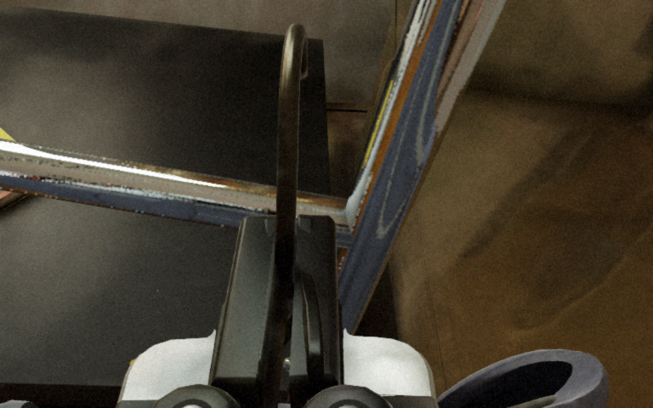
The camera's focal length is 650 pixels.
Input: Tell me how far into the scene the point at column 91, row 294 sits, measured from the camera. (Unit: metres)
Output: Maybe 0.676 metres.
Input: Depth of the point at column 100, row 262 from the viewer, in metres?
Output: Estimated at 0.701 metres.
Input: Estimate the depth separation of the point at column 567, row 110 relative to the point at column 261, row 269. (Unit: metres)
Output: Close to 0.901 metres.
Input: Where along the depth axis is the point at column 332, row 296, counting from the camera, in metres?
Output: That's 0.095 metres.
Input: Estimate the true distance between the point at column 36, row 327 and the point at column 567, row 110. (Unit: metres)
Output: 0.792 metres
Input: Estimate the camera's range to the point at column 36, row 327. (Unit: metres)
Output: Approximately 0.645 metres.
